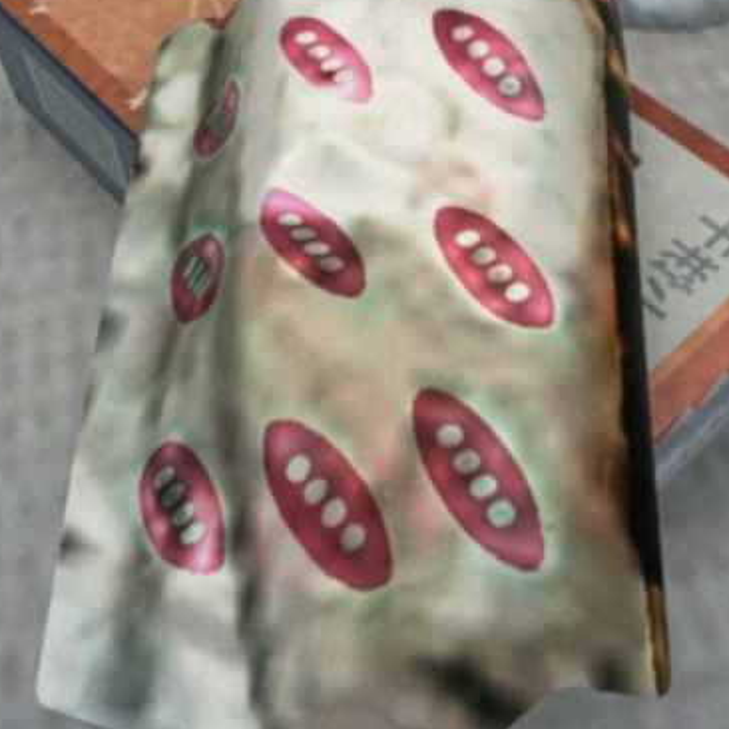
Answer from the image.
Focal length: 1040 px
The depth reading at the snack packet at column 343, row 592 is 15.4 cm.
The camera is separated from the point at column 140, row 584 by 16.2 cm.
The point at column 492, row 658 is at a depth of 14.7 cm.
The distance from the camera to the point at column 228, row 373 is 16.5 cm.
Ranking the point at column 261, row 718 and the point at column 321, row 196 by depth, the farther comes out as the point at column 321, row 196.
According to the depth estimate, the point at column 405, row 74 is 18.4 cm from the camera.
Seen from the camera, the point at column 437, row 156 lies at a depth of 17.7 cm.
